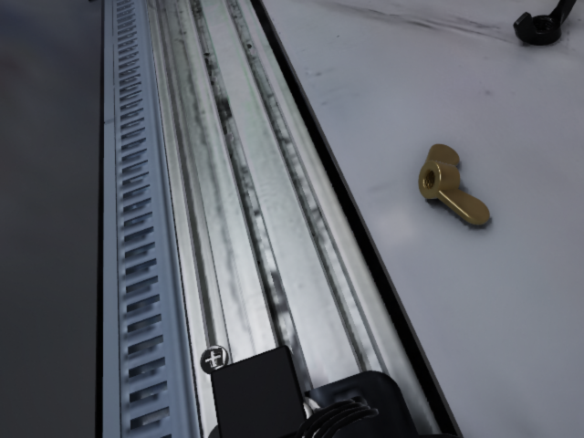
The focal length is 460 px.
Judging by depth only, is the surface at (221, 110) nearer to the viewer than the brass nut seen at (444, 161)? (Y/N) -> N
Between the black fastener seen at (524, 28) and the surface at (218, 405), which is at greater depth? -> black fastener seen at (524, 28)
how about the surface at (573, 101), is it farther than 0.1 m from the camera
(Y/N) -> Y
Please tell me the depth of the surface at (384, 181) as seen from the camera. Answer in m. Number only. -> 0.230
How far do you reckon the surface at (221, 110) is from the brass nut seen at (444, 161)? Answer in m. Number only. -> 0.155
